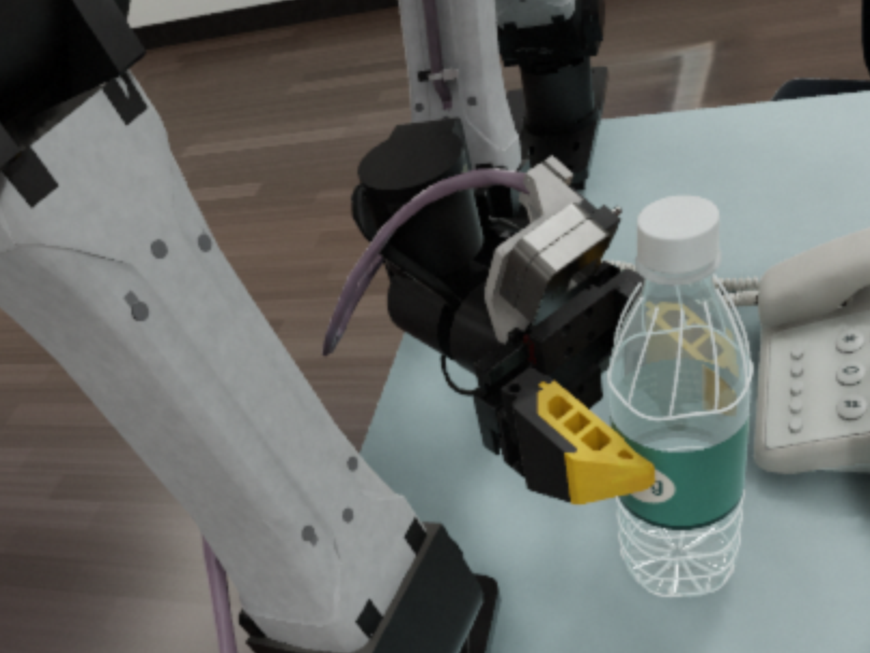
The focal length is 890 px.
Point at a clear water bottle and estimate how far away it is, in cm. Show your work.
Position in the image: (690, 376)
Endpoints: (609, 396), (749, 396)
Apparent span = 749 - 609 = 140 px
True span: about 5.8 cm
Distance = focal length * true span / apparent span = 890 * 5.8 / 140 = 36.9 cm
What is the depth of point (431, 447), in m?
0.61
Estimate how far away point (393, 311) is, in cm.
53.3
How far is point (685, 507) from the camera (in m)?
0.41
